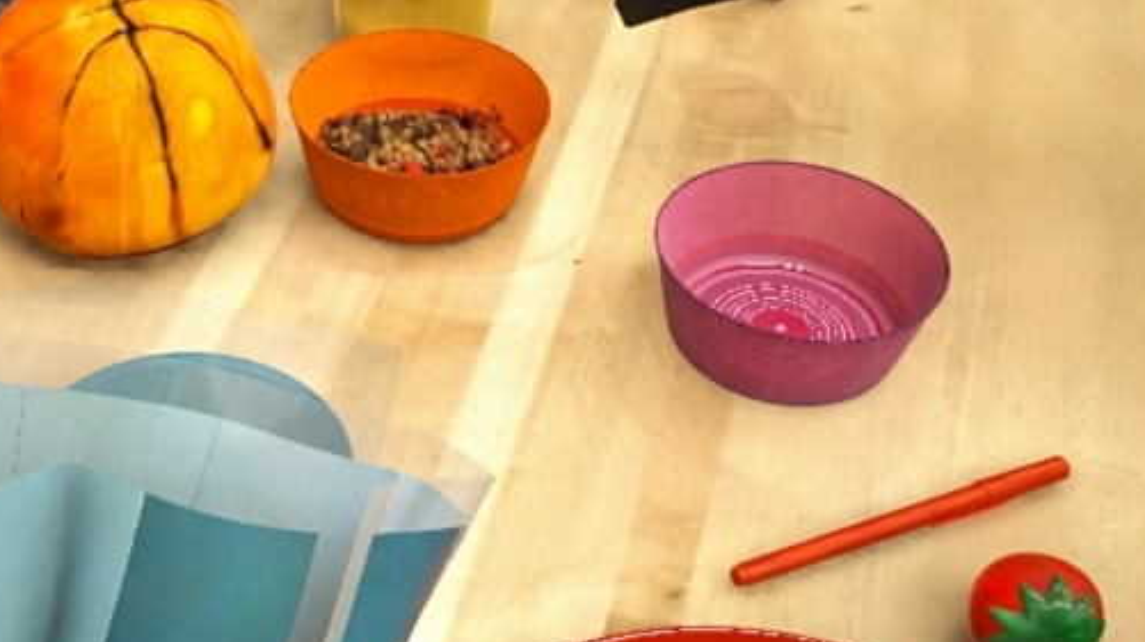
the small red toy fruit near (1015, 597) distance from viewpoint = 0.601 m
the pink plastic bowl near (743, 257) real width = 0.118 m
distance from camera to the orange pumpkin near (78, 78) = 0.728 m
